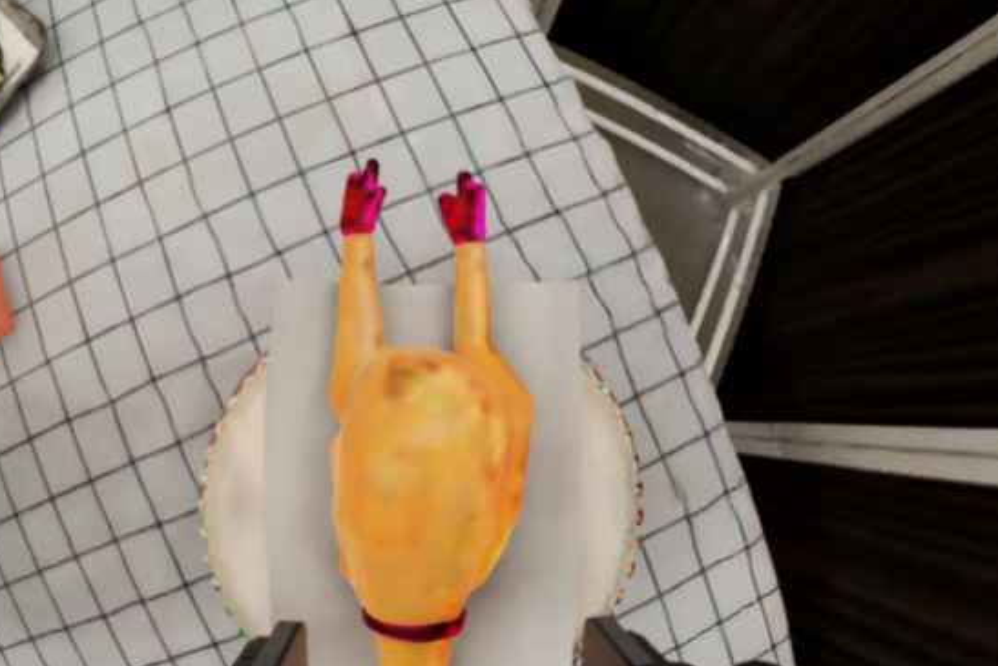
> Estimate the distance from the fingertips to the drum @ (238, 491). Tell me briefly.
approx 139 mm
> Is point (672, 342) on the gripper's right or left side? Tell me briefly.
Right for point (672, 342).
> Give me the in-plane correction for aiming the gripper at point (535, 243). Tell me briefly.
Approximately 75 mm to the right and 174 mm up.
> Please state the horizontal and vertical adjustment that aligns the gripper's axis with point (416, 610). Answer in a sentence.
To line the gripper up with point (416, 610) in its own frame, it should move 8 mm to the left and 10 mm down.
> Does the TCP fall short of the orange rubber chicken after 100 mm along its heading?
No.
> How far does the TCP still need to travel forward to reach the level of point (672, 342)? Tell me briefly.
Still 248 mm.
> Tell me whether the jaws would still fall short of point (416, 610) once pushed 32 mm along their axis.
Yes.
